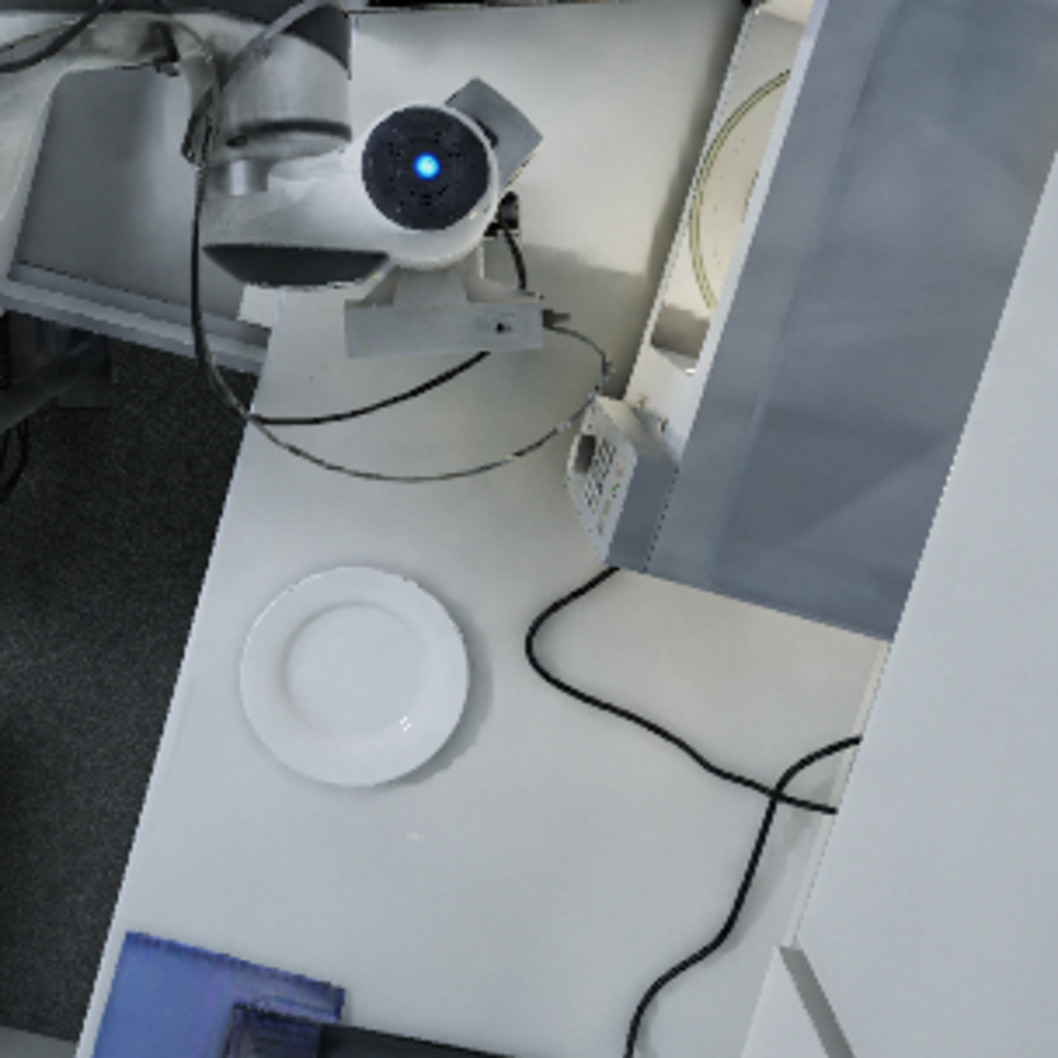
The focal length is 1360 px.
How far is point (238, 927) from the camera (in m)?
1.18
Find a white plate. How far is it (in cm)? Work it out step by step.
Position in the image: (370, 638)
Edge pixels: (275, 756), (432, 599)
Span in the image = sqrt((432 - 275)**2 + (756 - 599)**2) = 222 px
True span ~ 18.8 cm
Distance = focal length * true span / span in the image = 1360 * 18.8 / 222 = 115.2 cm
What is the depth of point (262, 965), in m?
1.18
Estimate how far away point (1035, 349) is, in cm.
45.5
